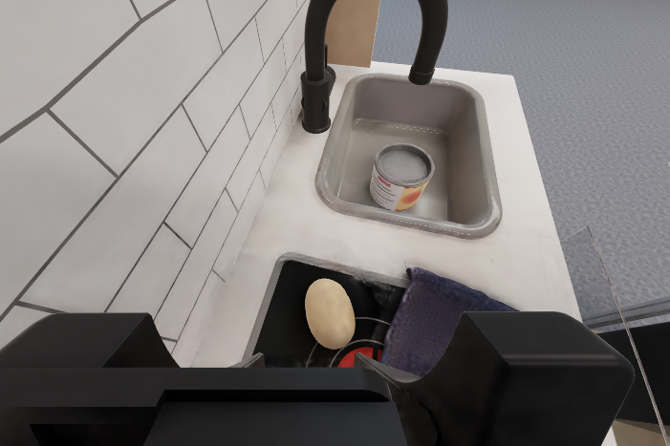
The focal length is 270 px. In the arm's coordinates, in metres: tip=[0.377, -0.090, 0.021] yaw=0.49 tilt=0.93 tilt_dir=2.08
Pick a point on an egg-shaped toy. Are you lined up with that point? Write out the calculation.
Egg-shaped toy: at (335, 309)
Going straight down, the gripper lands at: (312, 365)
Gap right in the image ≈ 0.017 m
Gap up in the image ≈ 0.030 m
Image right, in the arm's axes = (cos(yaw), sin(yaw)) = (cos(0.49), sin(0.49)) = (0.882, 0.471)
Image up, in the arm's axes = (-sin(yaw), cos(yaw)) = (-0.471, 0.882)
Move = gap right × image right + gap up × image up = 0.017 × (0.882, 0.471) + 0.030 × (-0.471, 0.882) = (0.001, 0.034) m
Goal = tip + move = (0.377, -0.090) + (0.001, 0.034) = (0.378, -0.056) m
Distance to move = √(0.001² + 0.034²) = 0.034 m
Lined up (within 0.02 m)? 0.034 ≥ 0.02, so no
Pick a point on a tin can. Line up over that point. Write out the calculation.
Tin can: at (402, 201)
Going straight down, the gripper lands at: (312, 365)
Gap right in the image ≈ 0.105 m
Gap up in the image ≈ 0.161 m
Image right, in the arm's axes = (cos(yaw), sin(yaw)) = (cos(0.49), sin(0.49)) = (0.882, 0.471)
Image up, in the arm's axes = (-sin(yaw), cos(yaw)) = (-0.471, 0.882)
Move = gap right × image right + gap up × image up = 0.105 × (0.882, 0.471) + 0.161 × (-0.471, 0.882) = (0.017, 0.191) m
Goal = tip + move = (0.377, -0.090) + (0.017, 0.191) = (0.394, 0.101) m
Distance to move = √(0.017² + 0.191²) = 0.192 m
Lined up to begin with (within 0.02 m)? 0.192 ≥ 0.02, so no
